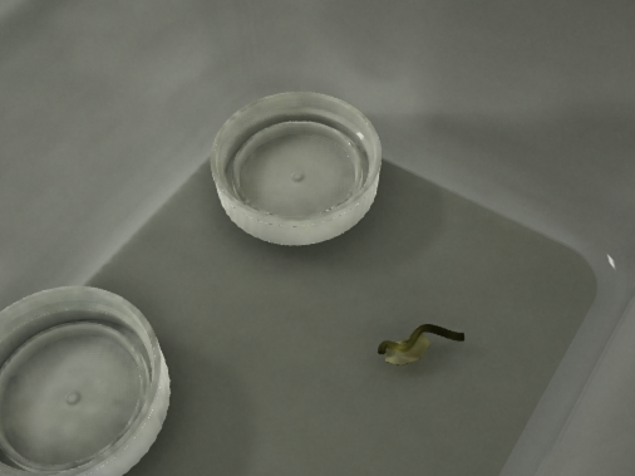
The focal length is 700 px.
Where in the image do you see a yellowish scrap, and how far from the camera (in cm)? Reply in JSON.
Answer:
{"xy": [407, 354], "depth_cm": 11.6}

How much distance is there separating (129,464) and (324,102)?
77mm

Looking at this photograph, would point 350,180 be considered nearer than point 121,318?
No

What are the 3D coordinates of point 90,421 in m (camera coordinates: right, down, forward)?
(-0.036, 0.029, 0.109)

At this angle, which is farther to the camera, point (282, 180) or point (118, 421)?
point (282, 180)

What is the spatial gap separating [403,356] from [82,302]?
5.4cm

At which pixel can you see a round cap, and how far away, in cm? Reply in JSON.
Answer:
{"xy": [58, 394], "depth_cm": 11.2}

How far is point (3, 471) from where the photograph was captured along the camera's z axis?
0.097 meters

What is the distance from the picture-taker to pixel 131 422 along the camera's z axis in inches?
4.19

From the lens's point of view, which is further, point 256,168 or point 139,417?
point 256,168

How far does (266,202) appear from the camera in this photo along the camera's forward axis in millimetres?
134

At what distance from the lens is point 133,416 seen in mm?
107

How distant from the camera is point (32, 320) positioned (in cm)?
11.6

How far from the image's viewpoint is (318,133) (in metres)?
0.143

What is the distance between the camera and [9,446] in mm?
106

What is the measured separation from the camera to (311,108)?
0.142 m

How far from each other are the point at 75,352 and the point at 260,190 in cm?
4.5

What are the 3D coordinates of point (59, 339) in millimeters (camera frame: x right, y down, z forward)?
(-44, 17, 118)
